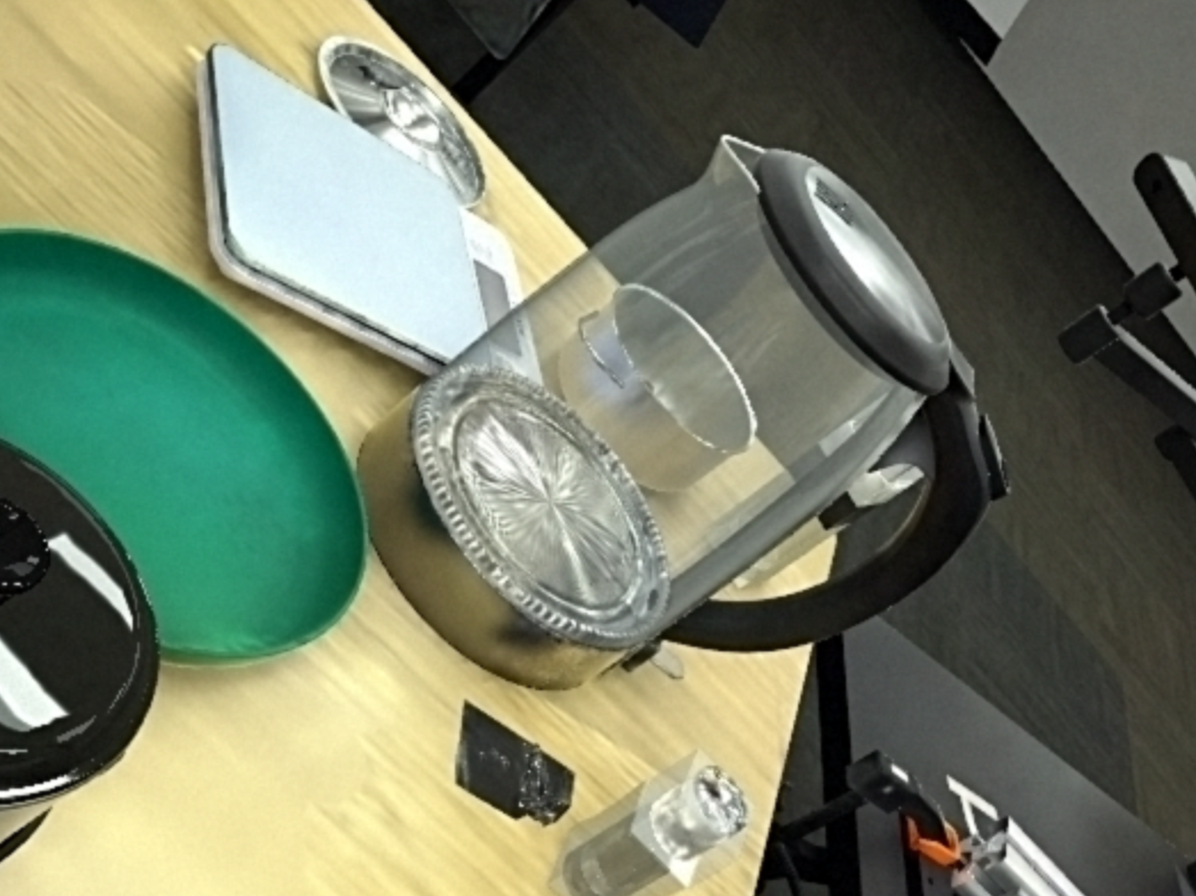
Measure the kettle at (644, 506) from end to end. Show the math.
True size ≈ 25.4 cm
Edges: (463, 655), (923, 278)
Size in pixels = √((923 - 463)² + (655 - 278)²) = 595 px
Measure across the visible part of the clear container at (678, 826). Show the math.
True size ≈ 4.7 cm
Edges: (623, 797), (680, 891)
Size in pixels = √((680 - 623)² + (891 - 797)²) = 110 px
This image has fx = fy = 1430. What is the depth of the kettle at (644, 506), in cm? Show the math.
Depth = focal length × true size / size in pixels = 1430 × 25.4 / 595 = 61.0 cm
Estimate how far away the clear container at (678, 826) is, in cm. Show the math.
Depth = focal length × true size / size in pixels = 1430 × 4.7 / 110 = 61.1 cm
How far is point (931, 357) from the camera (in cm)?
57.6
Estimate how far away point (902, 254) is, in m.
0.609
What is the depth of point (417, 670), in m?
0.601
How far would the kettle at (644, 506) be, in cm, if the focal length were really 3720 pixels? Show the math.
Depth = focal length × true size / size in pixels = 3720 × 25.4 / 595 = 158.8 cm
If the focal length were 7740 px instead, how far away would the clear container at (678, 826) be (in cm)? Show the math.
Depth = focal length × true size / size in pixels = 7740 × 4.7 / 110 = 330.7 cm
